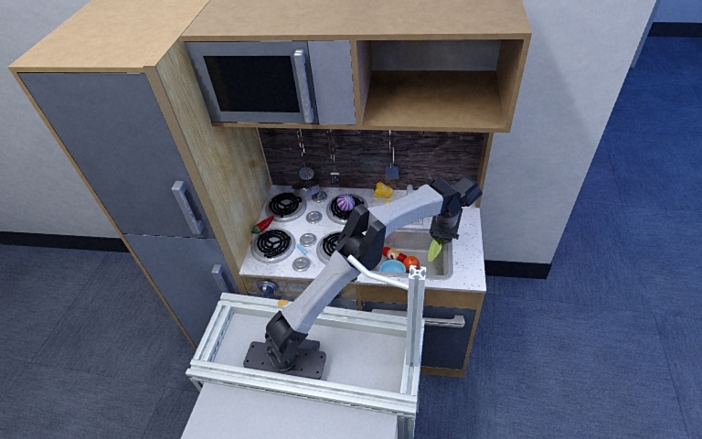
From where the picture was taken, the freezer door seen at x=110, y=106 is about 96 centimeters away.
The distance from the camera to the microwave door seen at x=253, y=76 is 101 centimeters.
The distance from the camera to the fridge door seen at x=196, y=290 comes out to 146 centimeters.
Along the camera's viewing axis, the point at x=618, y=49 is 121 centimeters out.
